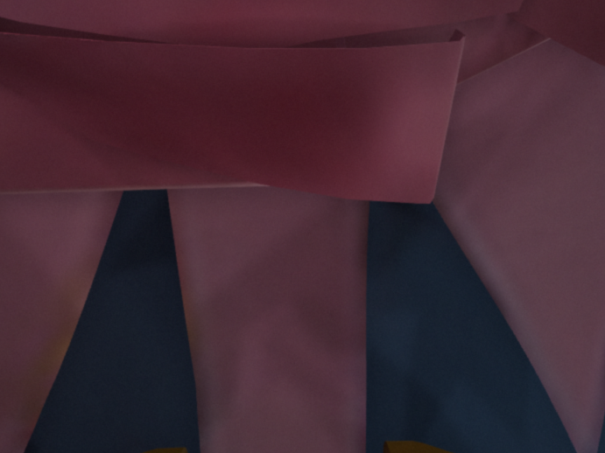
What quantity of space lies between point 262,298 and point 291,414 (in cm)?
1.9

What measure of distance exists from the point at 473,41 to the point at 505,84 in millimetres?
24

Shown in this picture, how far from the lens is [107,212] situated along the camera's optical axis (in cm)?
6.3

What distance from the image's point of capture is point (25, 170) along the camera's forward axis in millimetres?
39

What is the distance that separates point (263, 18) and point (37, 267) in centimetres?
4.0

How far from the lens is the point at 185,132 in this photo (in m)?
0.037

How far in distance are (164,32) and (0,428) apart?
6.3 centimetres

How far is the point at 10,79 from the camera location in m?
0.035

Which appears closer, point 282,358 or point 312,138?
point 312,138

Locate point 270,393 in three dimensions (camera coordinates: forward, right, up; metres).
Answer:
(0.084, -0.004, -0.022)

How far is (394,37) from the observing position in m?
0.042

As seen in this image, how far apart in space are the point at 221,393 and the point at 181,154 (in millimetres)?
51

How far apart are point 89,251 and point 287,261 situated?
0.023m

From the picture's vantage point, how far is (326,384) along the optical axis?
0.085 m

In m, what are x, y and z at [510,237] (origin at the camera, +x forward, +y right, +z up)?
(0.081, 0.027, -0.001)

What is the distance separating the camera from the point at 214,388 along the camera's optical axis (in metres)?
0.082

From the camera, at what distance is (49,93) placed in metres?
0.035

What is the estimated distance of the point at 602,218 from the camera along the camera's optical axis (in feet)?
0.269

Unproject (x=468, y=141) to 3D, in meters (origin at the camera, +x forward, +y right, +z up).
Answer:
(0.072, 0.019, 0.010)

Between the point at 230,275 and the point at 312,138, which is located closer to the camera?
the point at 312,138

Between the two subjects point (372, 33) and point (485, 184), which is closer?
point (372, 33)
